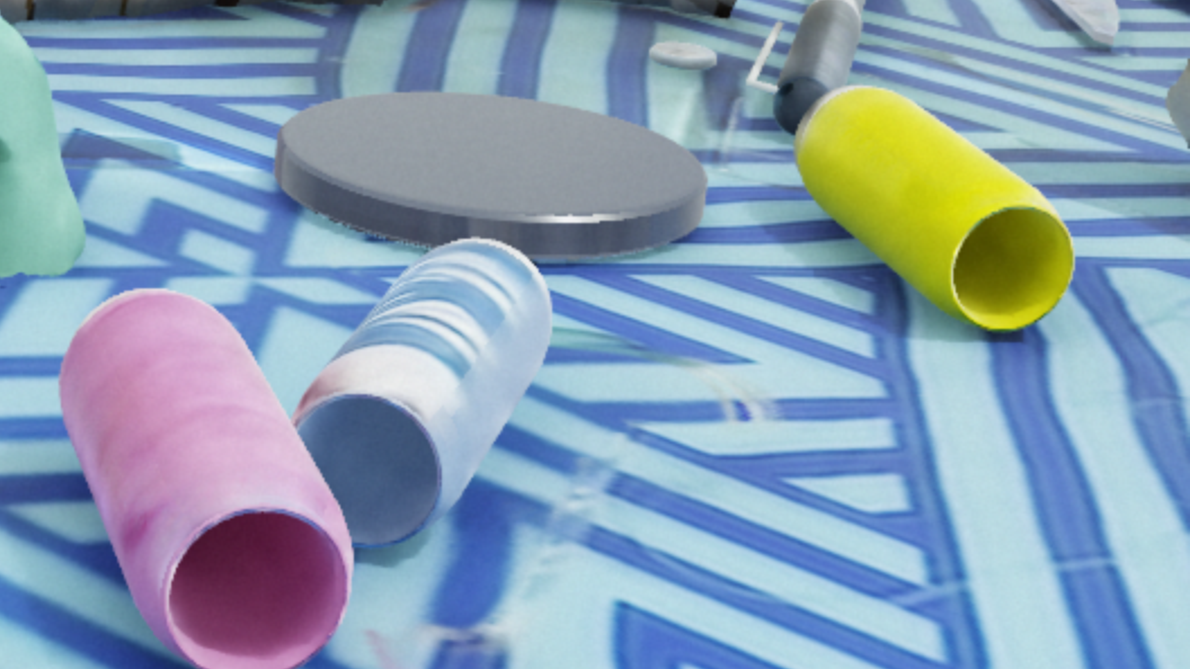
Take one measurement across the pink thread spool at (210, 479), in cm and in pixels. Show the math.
Actual span: about 2.1 cm
Opposite edges: (108, 531), (299, 436)
Span in pixels = sqrt((299 - 108)^2 + (531 - 436)^2) = 213 px
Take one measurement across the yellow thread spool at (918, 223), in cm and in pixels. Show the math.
Actual span: about 2.0 cm
Opposite edges: (885, 263), (980, 151)
Span in pixels = sqrt((980 - 885)^2 + (263 - 151)^2) = 147 px
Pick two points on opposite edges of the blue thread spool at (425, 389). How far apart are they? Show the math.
Actual span: about 1.9 cm
Opposite edges: (355, 331), (490, 443)
Span in pixels = sqrt((490 - 355)^2 + (443 - 331)^2) = 175 px
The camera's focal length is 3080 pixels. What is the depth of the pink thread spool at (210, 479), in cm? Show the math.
Distance = focal length * actual span / span in pixels = 3080 * 2.1 / 213 = 30.4 cm
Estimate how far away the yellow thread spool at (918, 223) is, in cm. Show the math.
Distance = focal length * actual span / span in pixels = 3080 * 2.0 / 147 = 41.9 cm
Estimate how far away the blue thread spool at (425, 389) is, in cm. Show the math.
Distance = focal length * actual span / span in pixels = 3080 * 1.9 / 175 = 33.4 cm
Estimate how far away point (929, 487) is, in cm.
36.2
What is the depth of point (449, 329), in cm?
34.1
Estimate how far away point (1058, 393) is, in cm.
39.7
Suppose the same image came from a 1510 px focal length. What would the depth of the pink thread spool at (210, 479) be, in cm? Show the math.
Distance = focal length * actual span / span in pixels = 1510 * 2.1 / 213 = 14.9 cm
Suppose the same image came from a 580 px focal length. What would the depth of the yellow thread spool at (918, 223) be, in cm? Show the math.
Distance = focal length * actual span / span in pixels = 580 * 2.0 / 147 = 7.9 cm
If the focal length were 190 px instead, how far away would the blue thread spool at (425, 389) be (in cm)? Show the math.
Distance = focal length * actual span / span in pixels = 190 * 1.9 / 175 = 2.1 cm
